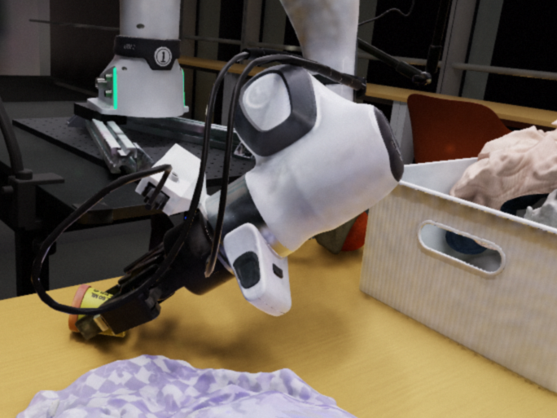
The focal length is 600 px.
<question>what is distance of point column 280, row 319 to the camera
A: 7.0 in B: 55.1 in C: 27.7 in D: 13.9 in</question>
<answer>C</answer>
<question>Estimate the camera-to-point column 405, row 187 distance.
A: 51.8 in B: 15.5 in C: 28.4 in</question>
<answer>C</answer>
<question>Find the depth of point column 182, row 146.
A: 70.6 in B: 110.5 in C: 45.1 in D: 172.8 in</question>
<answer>C</answer>
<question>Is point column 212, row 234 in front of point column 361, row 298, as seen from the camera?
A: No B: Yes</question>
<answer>B</answer>
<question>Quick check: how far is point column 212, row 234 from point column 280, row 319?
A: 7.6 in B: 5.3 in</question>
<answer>A</answer>
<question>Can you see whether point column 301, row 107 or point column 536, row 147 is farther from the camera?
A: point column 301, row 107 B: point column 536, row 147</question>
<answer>B</answer>
